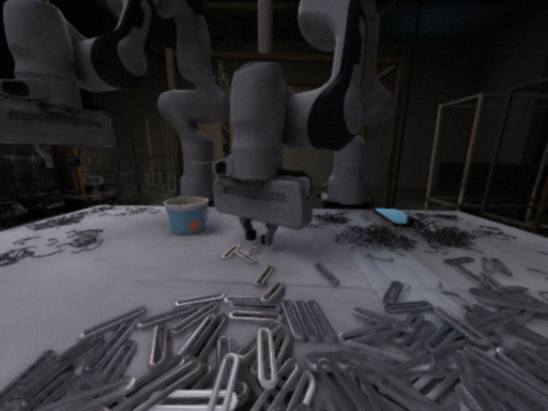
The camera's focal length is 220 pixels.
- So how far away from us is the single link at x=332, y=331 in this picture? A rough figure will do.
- Approx. 22 centimetres.
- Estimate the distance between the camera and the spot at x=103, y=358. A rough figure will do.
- Approx. 19 centimetres.
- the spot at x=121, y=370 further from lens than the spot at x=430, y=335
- No.
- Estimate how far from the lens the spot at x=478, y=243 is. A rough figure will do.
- Approx. 46 centimetres.
